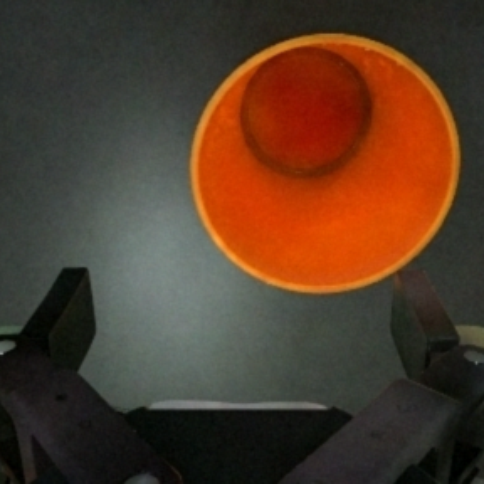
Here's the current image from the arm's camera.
If I'm looking through this camera, how far away is the orange plastic cup, in centimetres?
Answer:
25.4
Looking at the orange plastic cup, how wide is it, in centimetres?
Answer:
7.7
